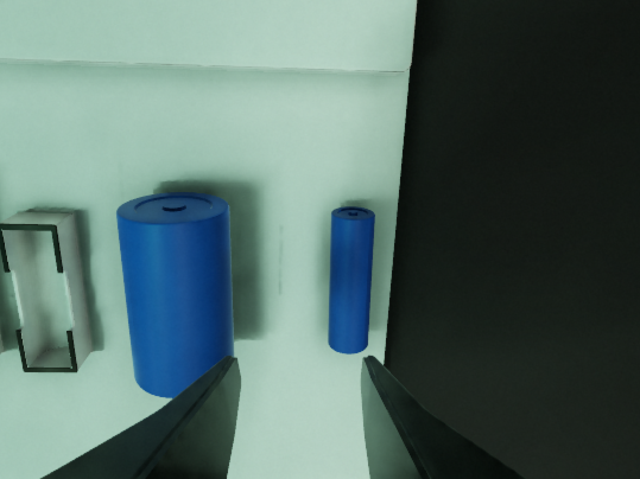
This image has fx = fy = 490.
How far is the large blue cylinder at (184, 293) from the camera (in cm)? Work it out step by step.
Actual size ≈ 3.2 cm
Endpoints: (126, 300), (232, 288)
Size in the image = √((232 − 126)² + (300 − 288)²) = 107 px
Depth = focal length × actual size ÷ size in the image = 490 × 3.2 ÷ 107 = 14.7 cm
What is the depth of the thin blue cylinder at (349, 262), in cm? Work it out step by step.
Actual size ≈ 5.1 cm
Endpoints: (345, 354), (353, 206)
Size in the image = √((353 − 345)² + (354 − 206)²) = 148 px
Depth = focal length × actual size ÷ size in the image = 490 × 5.1 ÷ 148 = 16.9 cm
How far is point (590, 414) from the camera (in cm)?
20.9
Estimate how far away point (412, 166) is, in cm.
17.3
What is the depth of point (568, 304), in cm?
19.2
